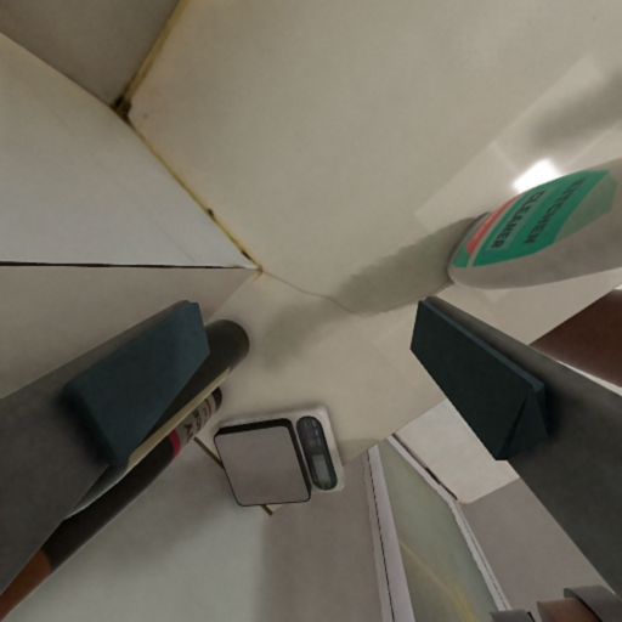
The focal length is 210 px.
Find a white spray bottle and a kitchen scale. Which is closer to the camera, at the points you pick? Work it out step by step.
White spray bottle: pixel (566, 224), depth: about 12.5 cm
Kitchen scale: pixel (305, 440), depth: about 30.2 cm
Compare the depths: 12.5 < 30.2
Answer: white spray bottle
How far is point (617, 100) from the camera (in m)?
0.205
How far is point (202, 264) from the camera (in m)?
0.177
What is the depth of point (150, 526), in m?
0.248
